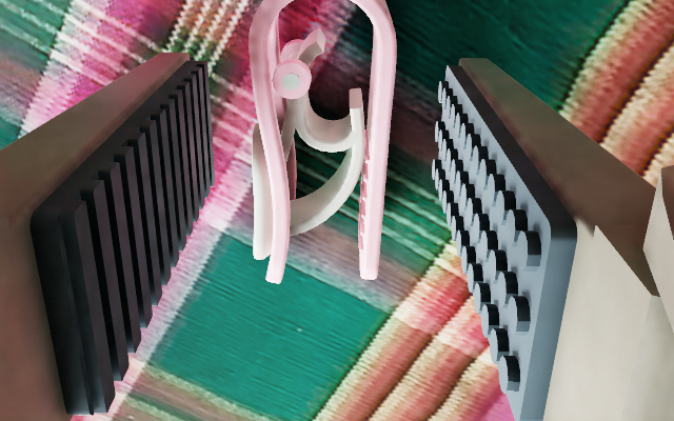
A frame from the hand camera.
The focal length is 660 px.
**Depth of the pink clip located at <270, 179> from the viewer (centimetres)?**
10.1 cm

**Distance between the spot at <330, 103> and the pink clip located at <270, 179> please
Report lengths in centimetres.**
2.2 cm

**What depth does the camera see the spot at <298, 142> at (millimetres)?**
119 mm

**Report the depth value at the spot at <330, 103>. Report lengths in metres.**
0.116 m

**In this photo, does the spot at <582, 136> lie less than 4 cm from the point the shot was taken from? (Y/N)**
N

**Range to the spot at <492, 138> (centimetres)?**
6.7 cm

